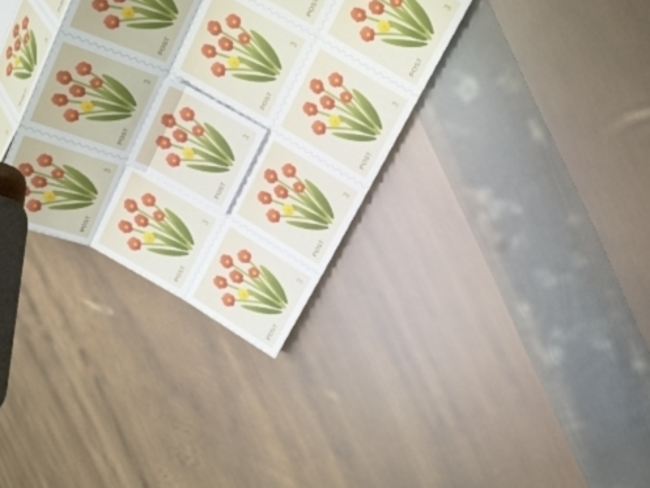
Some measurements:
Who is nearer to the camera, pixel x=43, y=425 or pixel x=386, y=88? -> Pixel x=386, y=88
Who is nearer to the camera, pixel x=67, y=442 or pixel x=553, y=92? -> Pixel x=553, y=92
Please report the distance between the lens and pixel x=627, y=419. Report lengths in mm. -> 226 mm
